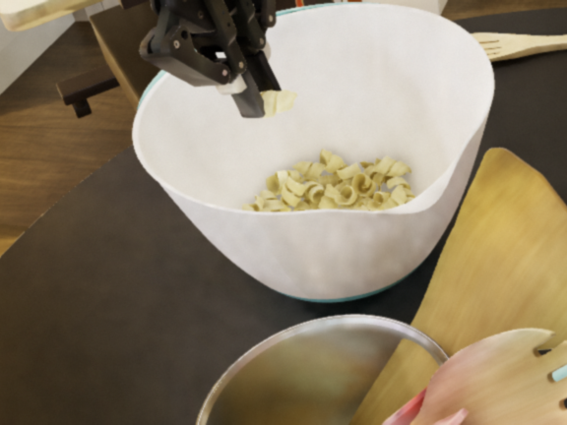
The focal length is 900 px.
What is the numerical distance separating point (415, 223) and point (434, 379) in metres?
0.23

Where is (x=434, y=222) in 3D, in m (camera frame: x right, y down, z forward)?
(0.111, 0.008, 0.657)

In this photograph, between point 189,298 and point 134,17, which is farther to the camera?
point 134,17

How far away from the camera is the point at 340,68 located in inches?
32.53

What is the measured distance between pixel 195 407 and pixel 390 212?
23.4 centimetres

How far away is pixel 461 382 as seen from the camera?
1.330 feet

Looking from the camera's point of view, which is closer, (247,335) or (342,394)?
(342,394)

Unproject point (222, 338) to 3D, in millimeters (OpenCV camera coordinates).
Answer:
(-50, 105, 743)

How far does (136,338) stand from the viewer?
2.512 ft

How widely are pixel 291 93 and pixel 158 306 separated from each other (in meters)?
0.26

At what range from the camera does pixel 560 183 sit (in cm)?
80.0

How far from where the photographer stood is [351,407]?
1.820 feet

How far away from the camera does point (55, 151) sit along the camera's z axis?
2532 millimetres

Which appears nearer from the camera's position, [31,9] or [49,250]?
[49,250]

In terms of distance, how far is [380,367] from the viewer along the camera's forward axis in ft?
1.73

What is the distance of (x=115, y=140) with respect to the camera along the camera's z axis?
251.1 cm

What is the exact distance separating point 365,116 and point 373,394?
1.218 feet
